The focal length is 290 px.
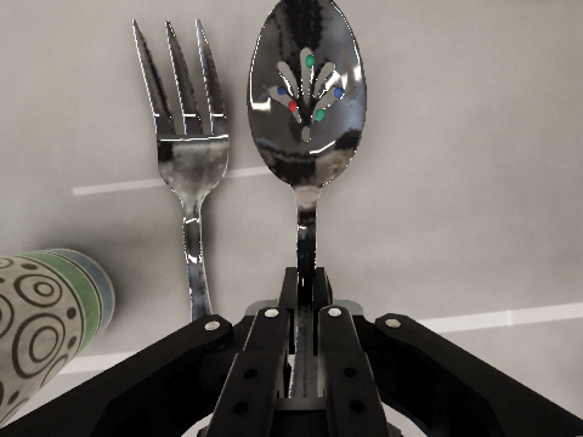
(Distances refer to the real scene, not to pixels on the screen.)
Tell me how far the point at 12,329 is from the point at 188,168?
9.6 cm

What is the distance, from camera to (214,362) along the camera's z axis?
9.1cm

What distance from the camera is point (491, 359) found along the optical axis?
0.172 m

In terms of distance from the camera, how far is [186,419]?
8.8 cm

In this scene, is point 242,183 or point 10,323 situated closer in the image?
point 10,323

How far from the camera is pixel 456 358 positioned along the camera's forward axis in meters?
0.074

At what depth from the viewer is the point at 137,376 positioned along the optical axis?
0.076m

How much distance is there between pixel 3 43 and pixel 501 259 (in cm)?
30.3

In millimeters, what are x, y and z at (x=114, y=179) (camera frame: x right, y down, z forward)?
(-99, -22, 171)

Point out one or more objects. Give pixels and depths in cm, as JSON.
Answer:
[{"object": "metal spoon", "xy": [303, 170], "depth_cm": 13.6}]

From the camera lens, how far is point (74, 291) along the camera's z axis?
0.149 metres

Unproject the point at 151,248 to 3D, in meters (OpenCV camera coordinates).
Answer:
(-0.081, 0.017, 0.175)

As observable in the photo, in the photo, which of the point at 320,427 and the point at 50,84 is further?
the point at 50,84

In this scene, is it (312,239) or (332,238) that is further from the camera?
(332,238)

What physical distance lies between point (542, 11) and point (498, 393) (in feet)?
0.640

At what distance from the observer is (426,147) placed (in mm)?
158

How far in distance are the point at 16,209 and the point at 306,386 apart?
19.0 centimetres

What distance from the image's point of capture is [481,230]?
16.2 centimetres
